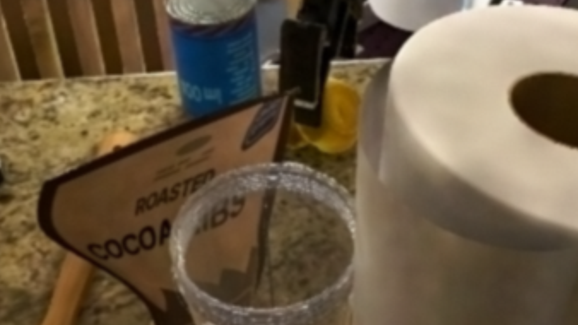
- I'd like the distance from the camera to point (560, 170). Give it in cm.
- 26.1 centimetres
- Verify: the blue can @ (206, 47) has smaller depth from the camera than the white paper towel roll @ (529, 240). Answer yes or no.
- no
- Looking at this photo, would you say point (500, 17) is nearer to the camera than the clear cup @ (260, 296)? Answer yes or no.
- yes
- Work out which of point (64, 12) and point (163, 76) is closer to the camera.
- point (163, 76)
- Which one is closer to the lens, point (69, 219) or point (419, 200), in this image?
- point (419, 200)
- If you measured straight from point (64, 12) to the blue can @ (206, 47) with a ruler, what would you get? Give it in cm.
- 113.1 centimetres
